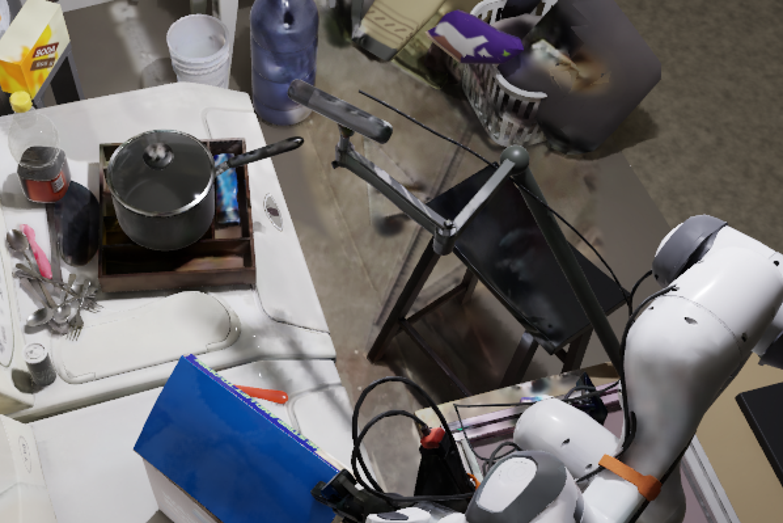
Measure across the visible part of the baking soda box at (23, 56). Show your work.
True size ~ 21.2 cm
Edges: (2, 91), (57, 3)
Size in pixels = sqrt((57 - 2)**2 + (91 - 3)**2) = 104 px
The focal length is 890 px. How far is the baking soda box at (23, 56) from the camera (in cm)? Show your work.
Depth = focal length * true size / size in pixels = 890 * 21.2 / 104 = 181.4 cm
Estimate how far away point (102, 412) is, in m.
1.565
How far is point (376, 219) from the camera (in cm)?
284.4
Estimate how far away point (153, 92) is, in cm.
188.2
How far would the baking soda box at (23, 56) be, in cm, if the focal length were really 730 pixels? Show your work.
Depth = focal length * true size / size in pixels = 730 * 21.2 / 104 = 148.8 cm
